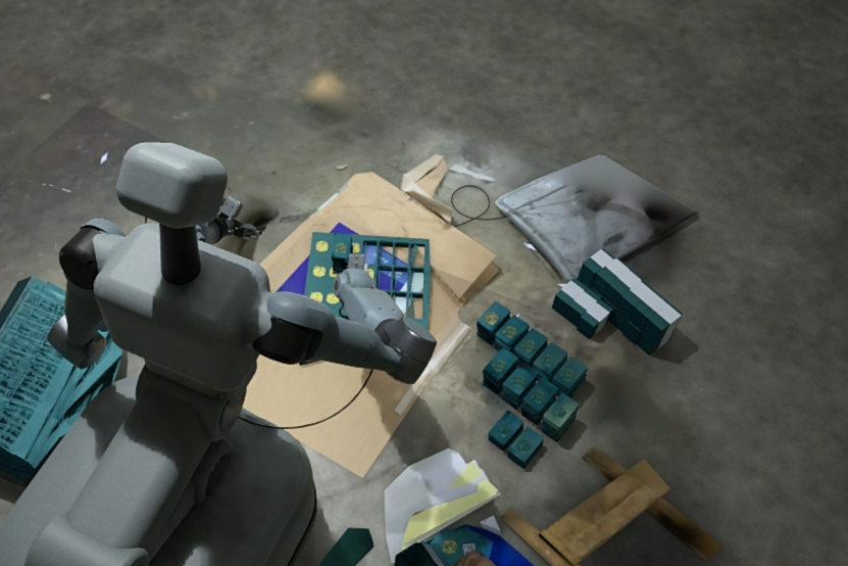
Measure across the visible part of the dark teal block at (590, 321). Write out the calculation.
Physical size ≈ 10.8 cm
Opposite edges: (579, 332), (609, 305)
Apparent size = √((609 - 579)² + (332 - 305)²) = 40 px
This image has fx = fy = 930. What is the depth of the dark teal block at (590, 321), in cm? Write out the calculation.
Distance from the camera = focal length × physical size / apparent size = 930 × 10.8 / 40 = 251.1 cm
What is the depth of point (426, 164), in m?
2.961
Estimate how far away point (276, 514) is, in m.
2.009
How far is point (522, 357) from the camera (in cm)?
246.3
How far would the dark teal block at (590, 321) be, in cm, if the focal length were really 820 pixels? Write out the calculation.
Distance from the camera = focal length × physical size / apparent size = 820 × 10.8 / 40 = 221.4 cm
